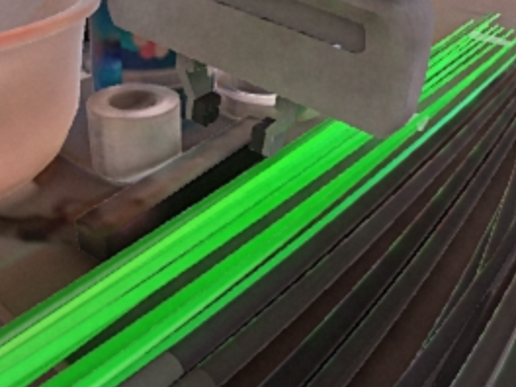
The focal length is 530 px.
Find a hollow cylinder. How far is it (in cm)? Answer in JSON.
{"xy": [143, 126], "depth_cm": 31.8}
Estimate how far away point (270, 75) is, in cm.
28.0
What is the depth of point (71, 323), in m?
0.20
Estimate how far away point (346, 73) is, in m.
0.26
